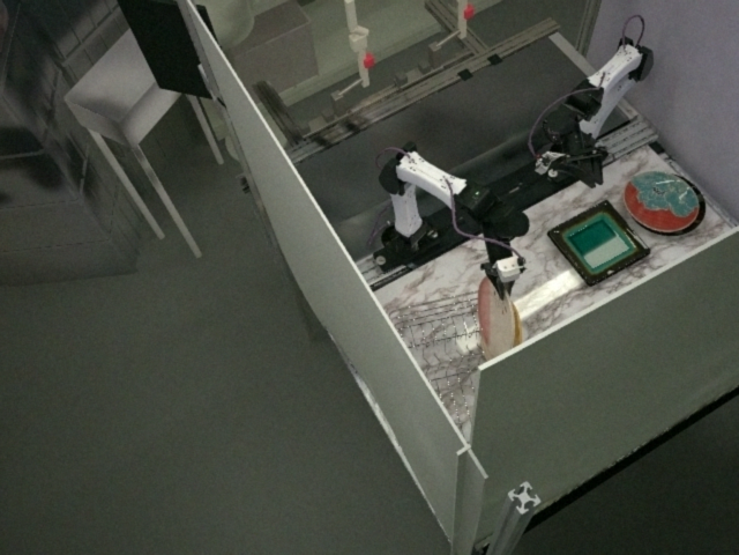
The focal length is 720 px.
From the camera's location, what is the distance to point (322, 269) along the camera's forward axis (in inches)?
58.71

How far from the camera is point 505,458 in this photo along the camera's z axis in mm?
1101

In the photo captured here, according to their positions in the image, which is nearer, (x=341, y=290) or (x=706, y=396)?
(x=341, y=290)

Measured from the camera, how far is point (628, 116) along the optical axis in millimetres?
2324

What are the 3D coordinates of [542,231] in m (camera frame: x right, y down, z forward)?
(0.516, -0.136, 2.150)

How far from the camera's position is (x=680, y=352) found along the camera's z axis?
3.642ft

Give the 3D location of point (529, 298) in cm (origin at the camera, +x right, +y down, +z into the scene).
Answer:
(45.6, 6.1, 204.9)

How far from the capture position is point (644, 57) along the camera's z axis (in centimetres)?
197.3

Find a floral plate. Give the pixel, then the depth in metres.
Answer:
[662,197], 2.145 metres

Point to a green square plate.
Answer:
(598,231)

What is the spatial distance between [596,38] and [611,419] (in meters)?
1.514

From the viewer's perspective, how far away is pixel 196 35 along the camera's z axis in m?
1.512

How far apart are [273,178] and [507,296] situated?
0.619 meters

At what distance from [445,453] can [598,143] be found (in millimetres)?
1434

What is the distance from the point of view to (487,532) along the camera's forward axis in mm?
1716

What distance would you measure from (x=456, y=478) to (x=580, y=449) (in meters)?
0.447

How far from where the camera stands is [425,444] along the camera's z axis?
1313 millimetres

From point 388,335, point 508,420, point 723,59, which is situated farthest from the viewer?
point 723,59

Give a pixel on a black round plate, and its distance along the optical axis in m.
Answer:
[685,230], 2.080 m

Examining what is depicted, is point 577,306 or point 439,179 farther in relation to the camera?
point 577,306
